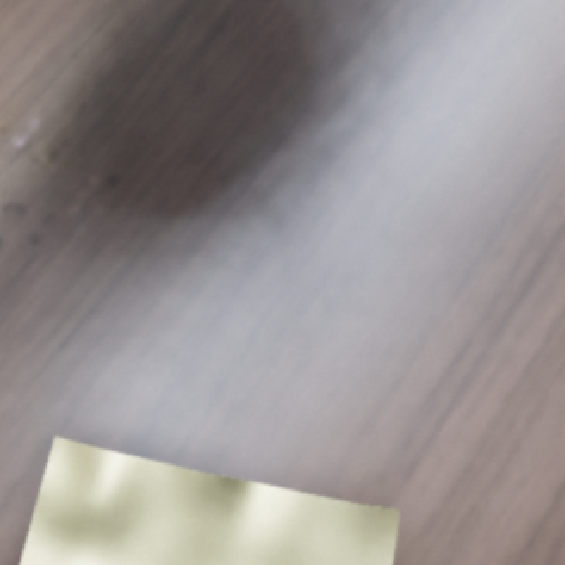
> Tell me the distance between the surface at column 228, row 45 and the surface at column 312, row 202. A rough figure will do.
~0.05 m.
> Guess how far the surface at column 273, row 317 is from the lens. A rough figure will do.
~0.22 m.
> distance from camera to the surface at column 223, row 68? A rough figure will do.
~0.24 m.
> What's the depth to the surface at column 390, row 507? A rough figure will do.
~0.22 m.
